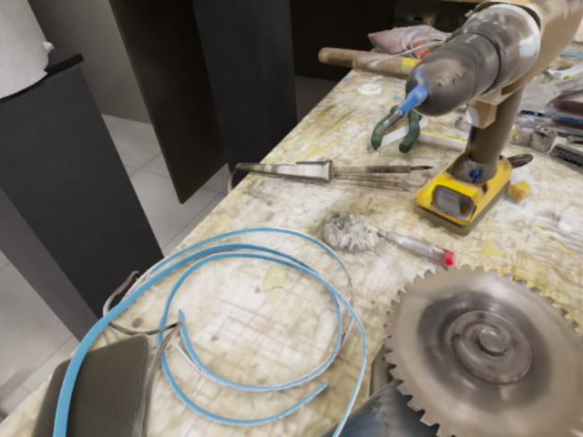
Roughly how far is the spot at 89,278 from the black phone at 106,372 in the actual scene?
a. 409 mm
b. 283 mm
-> b
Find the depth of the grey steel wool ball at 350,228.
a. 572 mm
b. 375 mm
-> b
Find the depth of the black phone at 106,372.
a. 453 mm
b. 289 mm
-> b
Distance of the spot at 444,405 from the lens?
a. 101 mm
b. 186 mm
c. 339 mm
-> b
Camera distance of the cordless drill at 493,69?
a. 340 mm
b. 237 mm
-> b
